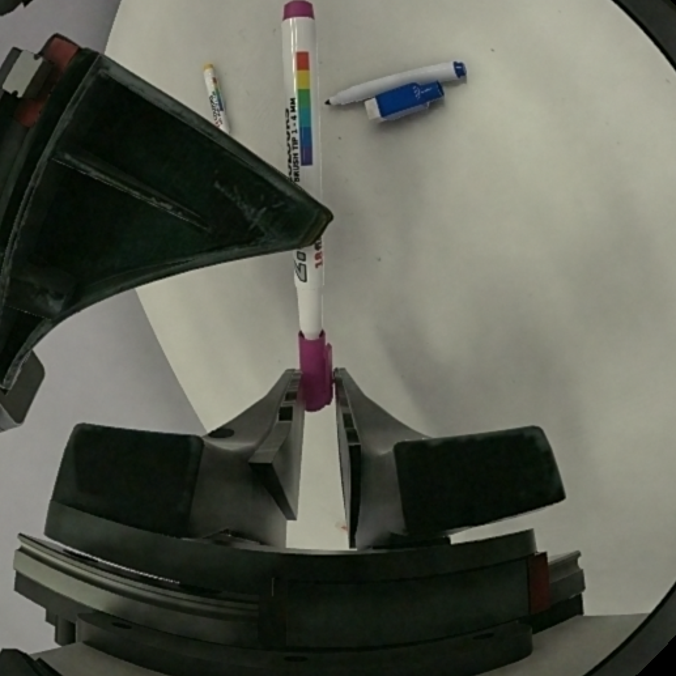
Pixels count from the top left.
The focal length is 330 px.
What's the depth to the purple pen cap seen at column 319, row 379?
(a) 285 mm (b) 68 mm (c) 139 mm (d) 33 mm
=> (c)
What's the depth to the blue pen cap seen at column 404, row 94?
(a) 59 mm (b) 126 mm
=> (b)
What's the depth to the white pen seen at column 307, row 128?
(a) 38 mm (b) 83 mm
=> (b)
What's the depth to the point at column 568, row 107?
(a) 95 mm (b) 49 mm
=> (a)
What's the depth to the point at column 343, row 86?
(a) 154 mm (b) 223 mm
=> (a)
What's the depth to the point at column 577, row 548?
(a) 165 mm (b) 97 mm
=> (a)
